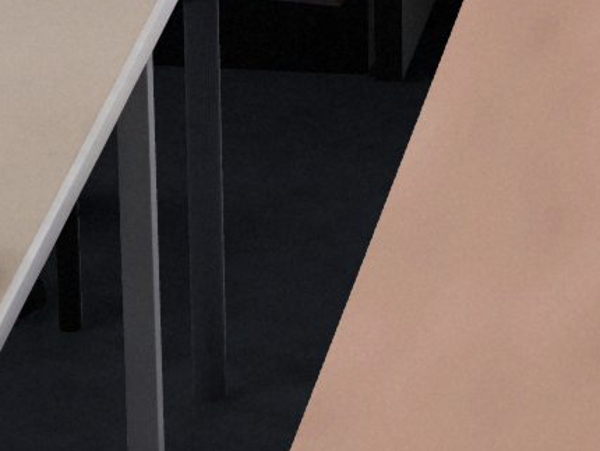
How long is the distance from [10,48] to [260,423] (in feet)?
3.670

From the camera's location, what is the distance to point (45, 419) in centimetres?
548.3

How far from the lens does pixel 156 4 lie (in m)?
4.556

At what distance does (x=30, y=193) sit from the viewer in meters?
4.113

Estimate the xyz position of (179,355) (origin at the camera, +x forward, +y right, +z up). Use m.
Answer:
(5.645, -0.146, -0.157)

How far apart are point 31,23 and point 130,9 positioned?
0.331 feet

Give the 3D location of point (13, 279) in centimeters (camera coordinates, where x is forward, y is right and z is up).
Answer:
(394.2, -24.3, -4.6)

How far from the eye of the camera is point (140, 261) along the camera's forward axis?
4.846 metres

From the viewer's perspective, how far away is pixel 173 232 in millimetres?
5996

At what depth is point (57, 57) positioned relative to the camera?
4420mm

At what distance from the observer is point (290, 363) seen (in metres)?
5.619

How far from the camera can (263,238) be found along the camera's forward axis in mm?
5975

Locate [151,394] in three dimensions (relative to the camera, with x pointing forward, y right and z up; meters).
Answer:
(4.904, -0.156, -0.178)

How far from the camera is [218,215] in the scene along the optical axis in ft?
17.825

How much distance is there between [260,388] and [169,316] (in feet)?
0.798
